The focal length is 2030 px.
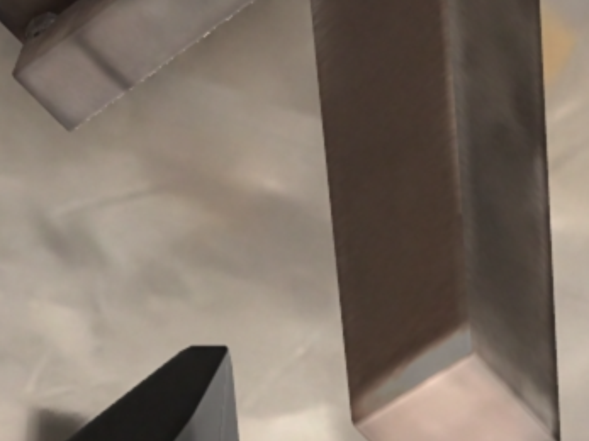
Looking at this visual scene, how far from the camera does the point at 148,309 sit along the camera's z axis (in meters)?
0.44

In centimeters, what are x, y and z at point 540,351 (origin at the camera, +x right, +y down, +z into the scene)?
(2.7, 1.4, 21.9)

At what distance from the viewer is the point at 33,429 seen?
0.46 m

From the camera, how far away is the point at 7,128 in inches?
16.58

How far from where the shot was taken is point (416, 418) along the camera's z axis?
0.686ft

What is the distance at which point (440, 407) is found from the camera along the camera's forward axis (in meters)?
0.21

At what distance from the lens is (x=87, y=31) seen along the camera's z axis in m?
0.39

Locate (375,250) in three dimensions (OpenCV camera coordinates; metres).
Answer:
(0.009, 0.003, 0.230)

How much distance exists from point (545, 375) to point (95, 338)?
0.24m

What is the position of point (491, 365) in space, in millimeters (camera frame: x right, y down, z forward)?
(20, 15, 206)

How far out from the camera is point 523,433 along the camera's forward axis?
0.21 m

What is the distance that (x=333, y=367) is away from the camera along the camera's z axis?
44.9 centimetres

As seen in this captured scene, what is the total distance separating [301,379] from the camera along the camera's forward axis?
1.480 ft

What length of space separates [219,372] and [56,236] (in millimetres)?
307
